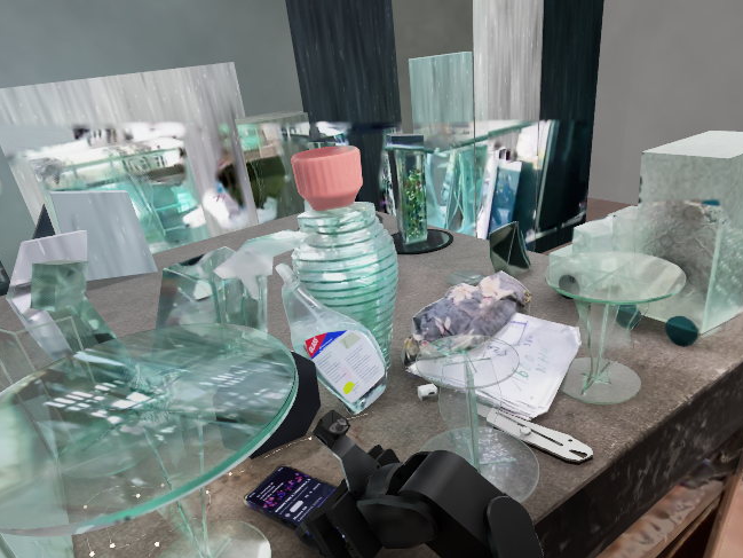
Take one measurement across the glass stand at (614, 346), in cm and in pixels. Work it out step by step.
Real span ≈ 21.3 cm
Endpoints: (614, 251), (614, 404)
Apparent span = 404 − 251 = 153 px
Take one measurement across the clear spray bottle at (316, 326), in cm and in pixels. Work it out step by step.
Real span ≈ 21.5 cm
Endpoints: (281, 288), (380, 395)
Apparent span = √((380 − 281)² + (395 − 288)²) = 146 px
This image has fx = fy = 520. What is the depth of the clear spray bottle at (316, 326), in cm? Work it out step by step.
Depth = focal length × real span / apparent span = 520 × 21.5 / 146 = 76.6 cm
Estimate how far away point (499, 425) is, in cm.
69.3
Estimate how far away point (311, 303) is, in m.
0.712
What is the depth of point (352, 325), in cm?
72.8
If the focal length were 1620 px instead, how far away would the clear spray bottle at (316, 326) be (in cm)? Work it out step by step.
Depth = focal length × real span / apparent span = 1620 × 21.5 / 146 = 238.6 cm
